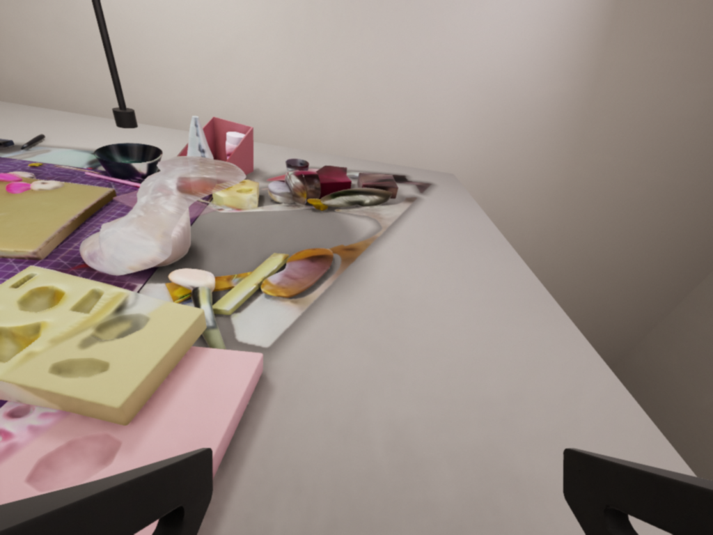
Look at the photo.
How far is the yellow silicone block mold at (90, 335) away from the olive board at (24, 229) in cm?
20.8
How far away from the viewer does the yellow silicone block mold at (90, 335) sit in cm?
18.8
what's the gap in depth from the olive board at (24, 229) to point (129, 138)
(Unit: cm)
27.7
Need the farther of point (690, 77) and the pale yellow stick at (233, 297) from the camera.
point (690, 77)
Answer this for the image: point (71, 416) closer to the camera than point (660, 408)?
yep
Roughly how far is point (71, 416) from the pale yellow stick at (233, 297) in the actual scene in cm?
13.1
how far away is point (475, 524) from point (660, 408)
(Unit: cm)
133.4
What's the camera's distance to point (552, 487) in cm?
19.8
